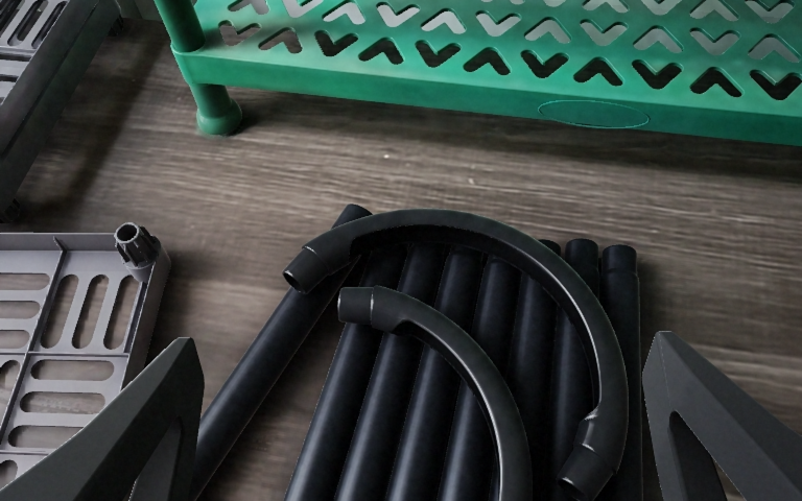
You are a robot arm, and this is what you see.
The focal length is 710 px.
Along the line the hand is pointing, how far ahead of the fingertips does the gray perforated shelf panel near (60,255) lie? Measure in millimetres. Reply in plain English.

About 244 millimetres, forward only.

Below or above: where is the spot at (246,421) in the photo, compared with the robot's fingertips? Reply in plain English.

In the photo, the spot at (246,421) is below the robot's fingertips.

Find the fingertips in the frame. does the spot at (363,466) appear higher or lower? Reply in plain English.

In the frame, the spot at (363,466) appears lower than the fingertips.

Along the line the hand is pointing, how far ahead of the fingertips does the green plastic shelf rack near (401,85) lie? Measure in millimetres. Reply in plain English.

About 292 millimetres, forward only.

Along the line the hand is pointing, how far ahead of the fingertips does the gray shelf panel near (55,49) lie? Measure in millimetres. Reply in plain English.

About 364 millimetres, forward only.

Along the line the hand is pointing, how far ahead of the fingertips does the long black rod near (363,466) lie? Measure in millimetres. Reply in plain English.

About 102 millimetres, forward only.

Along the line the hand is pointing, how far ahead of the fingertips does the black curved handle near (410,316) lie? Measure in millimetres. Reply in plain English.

About 160 millimetres, forward only.

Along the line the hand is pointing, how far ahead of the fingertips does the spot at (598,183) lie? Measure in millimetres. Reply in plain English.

About 276 millimetres, forward only.

